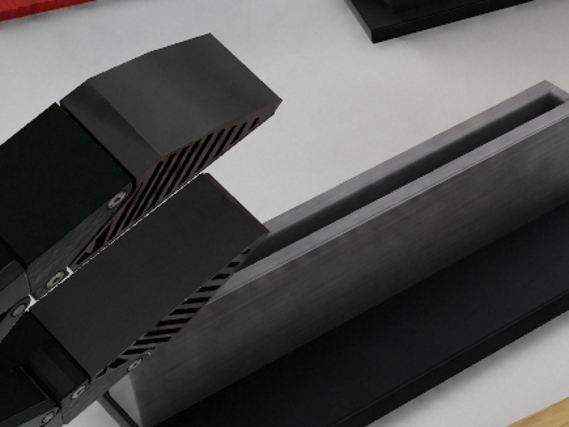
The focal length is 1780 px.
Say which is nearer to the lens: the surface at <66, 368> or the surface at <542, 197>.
The surface at <66, 368>, by the look of it.
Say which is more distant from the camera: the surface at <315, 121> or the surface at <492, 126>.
It's the surface at <315, 121>.
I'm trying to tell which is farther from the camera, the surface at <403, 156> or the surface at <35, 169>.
My answer is the surface at <403, 156>.
